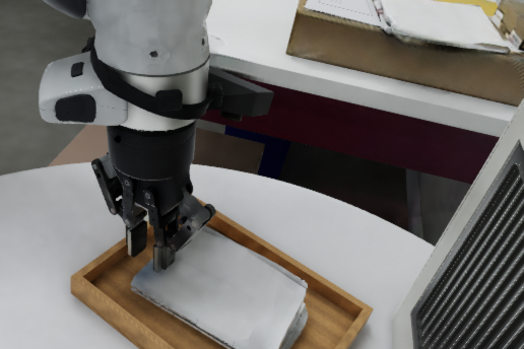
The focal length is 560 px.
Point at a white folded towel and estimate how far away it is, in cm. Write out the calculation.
Pixel: (270, 324)
Edges: (201, 331), (250, 250)
Span in the image = √((250 − 201)² + (331 − 250)²) = 95 px
True span ≈ 8.9 cm
Depth = focal length × true span / span in the image = 560 × 8.9 / 95 = 52.5 cm
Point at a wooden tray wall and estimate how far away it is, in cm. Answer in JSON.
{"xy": [148, 336], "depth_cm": 49.9}
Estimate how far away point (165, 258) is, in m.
0.537
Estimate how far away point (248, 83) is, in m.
0.504
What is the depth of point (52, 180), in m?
0.678
